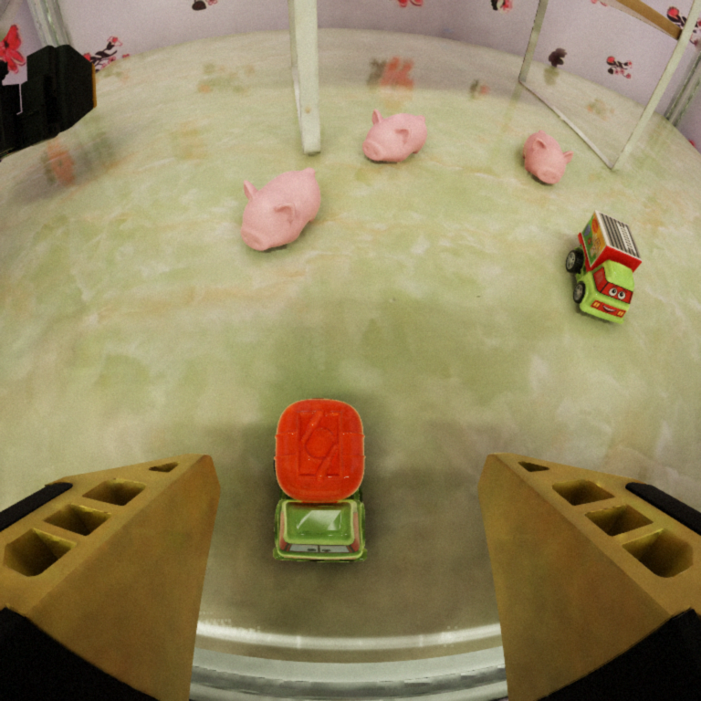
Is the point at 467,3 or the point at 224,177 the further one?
the point at 467,3

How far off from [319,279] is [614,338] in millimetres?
160

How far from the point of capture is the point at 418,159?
0.711 ft

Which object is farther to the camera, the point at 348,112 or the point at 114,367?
the point at 348,112

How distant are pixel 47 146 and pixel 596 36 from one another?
834 millimetres

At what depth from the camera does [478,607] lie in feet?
0.335

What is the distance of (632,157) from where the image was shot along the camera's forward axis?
275mm

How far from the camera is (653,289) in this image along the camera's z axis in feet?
0.585

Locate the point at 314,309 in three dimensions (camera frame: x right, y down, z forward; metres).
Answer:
(-0.016, -0.018, 0.157)

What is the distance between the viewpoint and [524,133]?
25.5 cm

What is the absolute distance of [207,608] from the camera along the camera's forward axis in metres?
0.098

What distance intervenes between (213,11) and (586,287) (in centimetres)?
65.2

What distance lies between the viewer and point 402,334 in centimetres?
15.3

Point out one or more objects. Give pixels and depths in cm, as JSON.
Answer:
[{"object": "pink plastic toy pig", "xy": [274, 207], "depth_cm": 15.2}, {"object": "toy truck", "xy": [311, 440], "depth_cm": 9.5}, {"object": "wooden shelf", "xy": [621, 160], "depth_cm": 23.1}]

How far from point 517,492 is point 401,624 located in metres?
0.078

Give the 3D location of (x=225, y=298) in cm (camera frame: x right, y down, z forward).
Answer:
(-5.8, -2.4, 15.8)

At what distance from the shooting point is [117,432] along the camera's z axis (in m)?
0.126

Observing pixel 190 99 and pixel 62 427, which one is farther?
pixel 190 99
